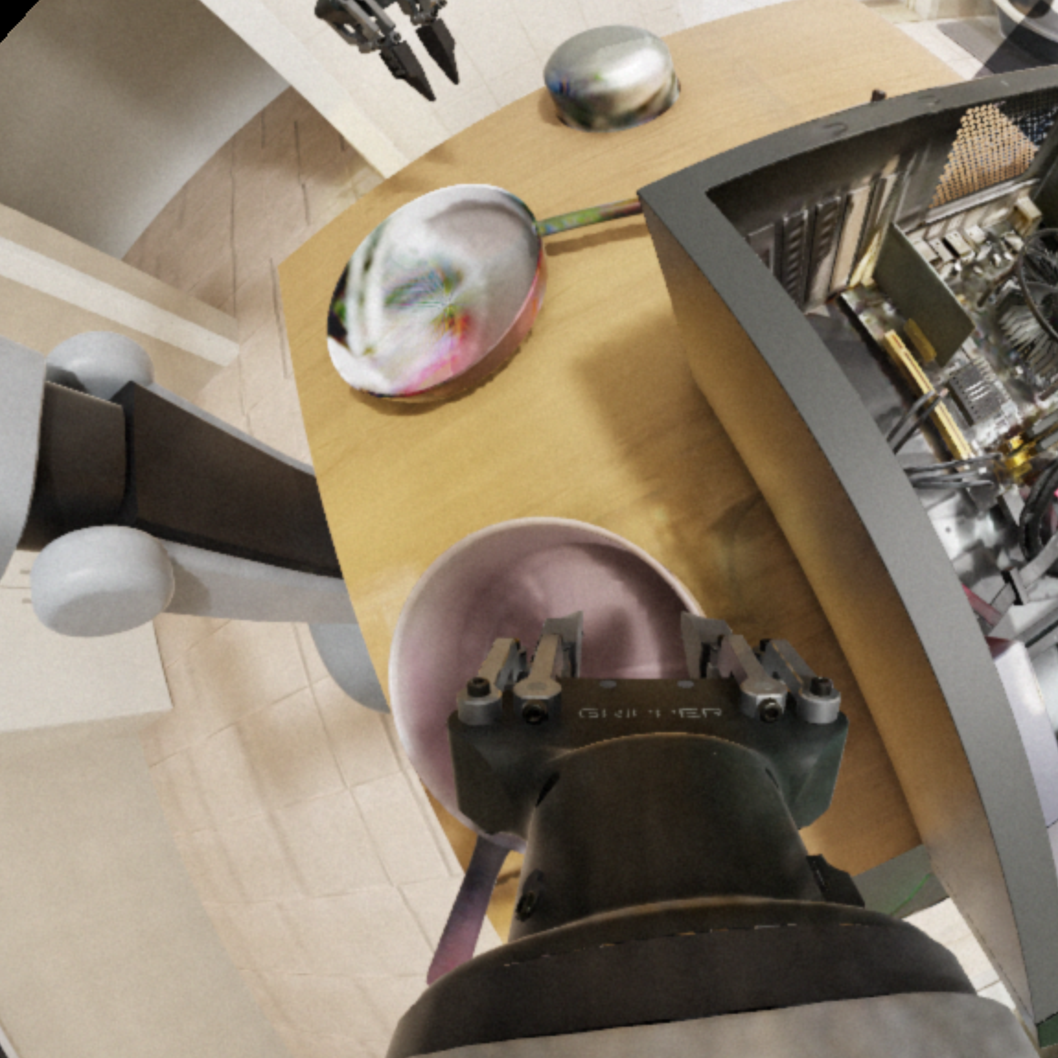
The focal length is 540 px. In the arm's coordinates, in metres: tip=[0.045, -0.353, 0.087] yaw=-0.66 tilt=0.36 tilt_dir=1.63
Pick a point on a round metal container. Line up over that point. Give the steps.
Round metal container: pixel (617, 65)
Going straight down, the gripper lands at: (667, 608)
Gap right in the picture ≈ -0.019 m
Gap up in the picture ≈ 0.436 m
Picture right, in the arm's axes = (cos(yaw), sin(yaw)) = (cos(-0.66), sin(-0.66)) = (0.790, -0.613)
Picture up, in the arm's axes = (-sin(yaw), cos(yaw)) = (0.613, 0.790)
Move = gap right · picture right + gap up · picture up = -0.019 · (0.790, -0.613) + 0.436 · (0.613, 0.790) = (0.252, 0.356) m
New position = tip + move = (0.045, -0.353) + (0.252, 0.356) = (0.297, 0.003) m
Length of the move = √(0.252² + 0.356²) = 0.436 m
Already lined up (within 0.02 m)? 0.436 ≥ 0.02, so no
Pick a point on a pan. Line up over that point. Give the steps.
Pan: pixel (466, 313)
Going straight down, the gripper lands at: (667, 608)
Gap right in the picture ≈ -0.158 m
Gap up in the picture ≈ 0.229 m
Picture right, in the arm's axes = (cos(yaw), sin(yaw)) = (cos(-0.66), sin(-0.66)) = (0.790, -0.613)
Picture up, in the arm's axes = (-sin(yaw), cos(yaw)) = (0.613, 0.790)
Move = gap right · picture right + gap up · picture up = -0.158 · (0.790, -0.613) + 0.229 · (0.613, 0.790) = (0.016, 0.278) m
New position = tip + move = (0.045, -0.353) + (0.016, 0.278) = (0.061, -0.075) m
Length of the move = √(0.016² + 0.278²) = 0.278 m
Already lined up (within 0.02 m)? 0.278 ≥ 0.02, so no
